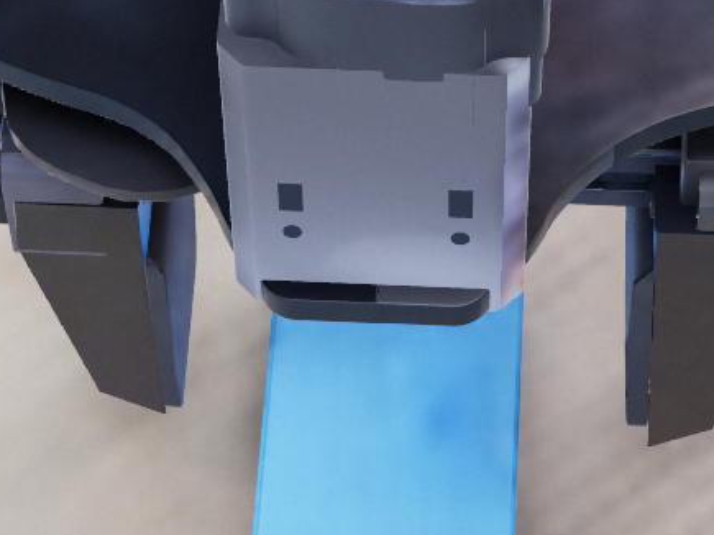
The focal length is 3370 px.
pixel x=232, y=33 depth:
302 mm
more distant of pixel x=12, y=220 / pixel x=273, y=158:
Pixel x=12, y=220
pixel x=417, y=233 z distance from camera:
319 mm
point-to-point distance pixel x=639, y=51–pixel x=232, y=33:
57 mm
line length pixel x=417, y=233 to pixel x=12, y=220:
59 mm
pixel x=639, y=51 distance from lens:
343 mm
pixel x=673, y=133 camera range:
340 mm
